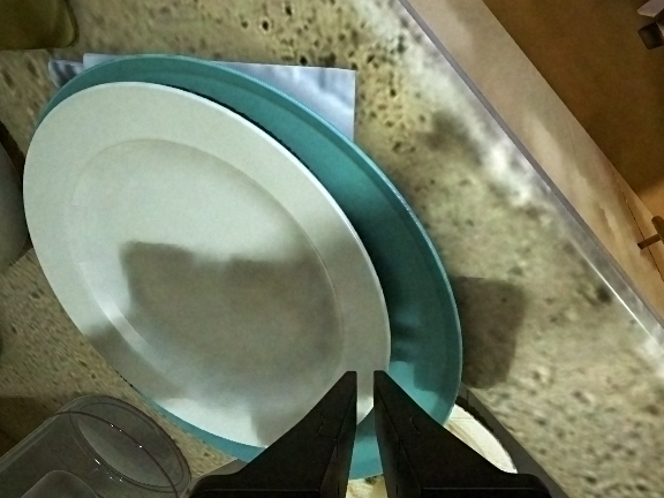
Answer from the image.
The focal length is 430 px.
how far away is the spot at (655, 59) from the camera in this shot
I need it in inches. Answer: I'd say 32.6 inches.
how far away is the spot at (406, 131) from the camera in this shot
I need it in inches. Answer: I'd say 7.0 inches.
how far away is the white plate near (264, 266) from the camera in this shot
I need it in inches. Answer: I'd say 9.1 inches.
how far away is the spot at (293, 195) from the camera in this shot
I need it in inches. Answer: I'd say 7.1 inches.
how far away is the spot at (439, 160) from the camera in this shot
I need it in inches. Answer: I'd say 7.0 inches.
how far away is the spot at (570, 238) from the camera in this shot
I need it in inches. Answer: I'd say 6.8 inches.
